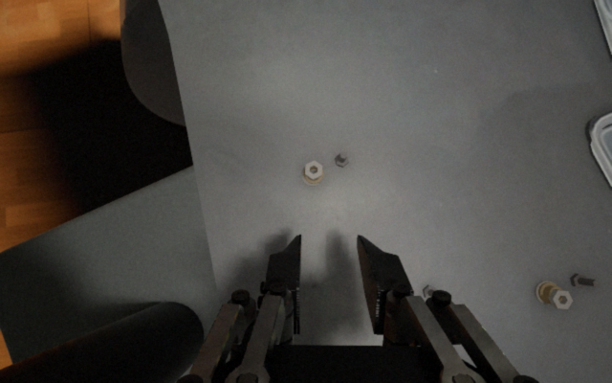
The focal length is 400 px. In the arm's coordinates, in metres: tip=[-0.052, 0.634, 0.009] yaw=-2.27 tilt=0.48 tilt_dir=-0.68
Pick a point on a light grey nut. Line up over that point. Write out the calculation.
Light grey nut: at (563, 294)
Going straight down, the gripper lands at: (323, 240)
Error right in the picture ~ 0.153 m
Error up in the picture ~ -0.034 m
Picture right, in the arm's axes = (cos(yaw), sin(yaw)) = (cos(-2.27), sin(-2.27)) = (-0.644, -0.765)
Picture up, in the arm's axes = (-sin(yaw), cos(yaw)) = (0.765, -0.644)
Move = error right * picture right + error up * picture up = 0.153 * (-0.644, -0.765) + (-0.034) * (0.765, -0.644) = (-0.125, -0.095) m
Goal = tip + move = (-0.052, 0.634) + (-0.125, -0.095) = (-0.177, 0.539) m
Length of the move = sqrt((-0.125)**2 + (-0.095)**2) = 0.157 m
Lined up already (within 0.02 m)? 0.157 >= 0.02, so no
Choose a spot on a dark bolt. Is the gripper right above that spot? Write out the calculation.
Dark bolt: at (579, 281)
Going straight down, the gripper lands at: (323, 240)
Error right in the picture ~ 0.170 m
Error up in the picture ~ -0.027 m
Picture right, in the arm's axes = (cos(yaw), sin(yaw)) = (cos(-2.27), sin(-2.27)) = (-0.644, -0.765)
Picture up, in the arm's axes = (-sin(yaw), cos(yaw)) = (0.765, -0.644)
Move = error right * picture right + error up * picture up = 0.170 * (-0.644, -0.765) + (-0.027) * (0.765, -0.644) = (-0.130, -0.113) m
Goal = tip + move = (-0.052, 0.634) + (-0.130, -0.113) = (-0.182, 0.521) m
Length of the move = sqrt((-0.130)**2 + (-0.113)**2) = 0.172 m
Lined up (within 0.02 m)? 0.172 >= 0.02, so no
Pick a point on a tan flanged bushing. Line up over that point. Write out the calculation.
Tan flanged bushing: at (542, 293)
Going straight down, the gripper lands at: (323, 240)
Error right in the picture ~ 0.146 m
Error up in the picture ~ -0.035 m
Picture right, in the arm's axes = (cos(yaw), sin(yaw)) = (cos(-2.27), sin(-2.27)) = (-0.644, -0.765)
Picture up, in the arm's axes = (-sin(yaw), cos(yaw)) = (0.765, -0.644)
Move = error right * picture right + error up * picture up = 0.146 * (-0.644, -0.765) + (-0.035) * (0.765, -0.644) = (-0.121, -0.089) m
Goal = tip + move = (-0.052, 0.634) + (-0.121, -0.089) = (-0.173, 0.545) m
Length of the move = sqrt((-0.121)**2 + (-0.089)**2) = 0.150 m
Lined up already (within 0.02 m)? 0.150 >= 0.02, so no
